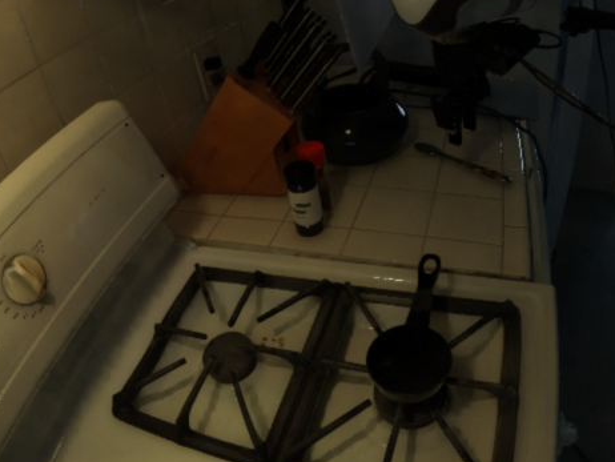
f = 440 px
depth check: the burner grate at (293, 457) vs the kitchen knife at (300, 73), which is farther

kitchen knife

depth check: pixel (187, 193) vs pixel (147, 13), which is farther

pixel (187, 193)

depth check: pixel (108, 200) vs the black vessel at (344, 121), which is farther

black vessel at (344, 121)

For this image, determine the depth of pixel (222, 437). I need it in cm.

46.8

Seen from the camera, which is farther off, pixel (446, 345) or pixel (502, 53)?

pixel (502, 53)

